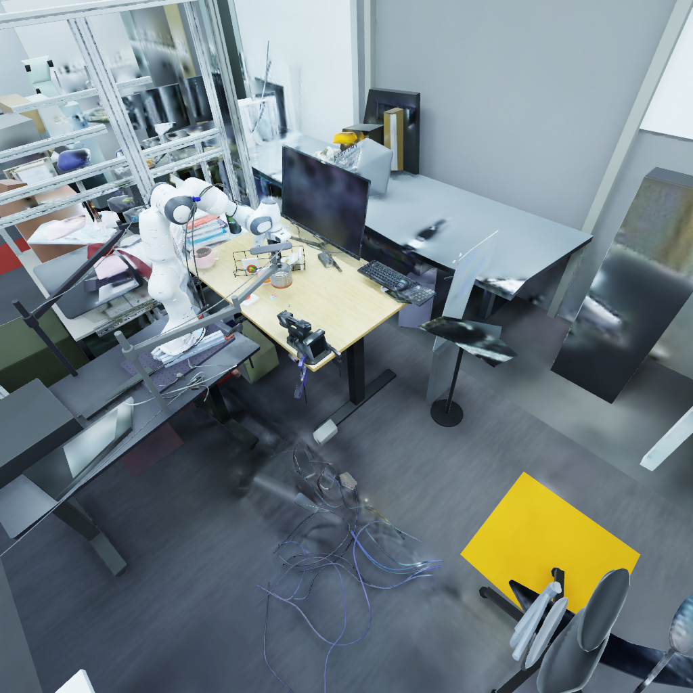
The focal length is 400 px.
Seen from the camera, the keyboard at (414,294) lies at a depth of 201 centimetres.
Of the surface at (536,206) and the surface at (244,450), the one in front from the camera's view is the surface at (244,450).
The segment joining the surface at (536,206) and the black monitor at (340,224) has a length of 143 centimetres.
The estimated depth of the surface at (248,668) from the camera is 167 centimetres.
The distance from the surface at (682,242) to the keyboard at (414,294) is 118 centimetres.
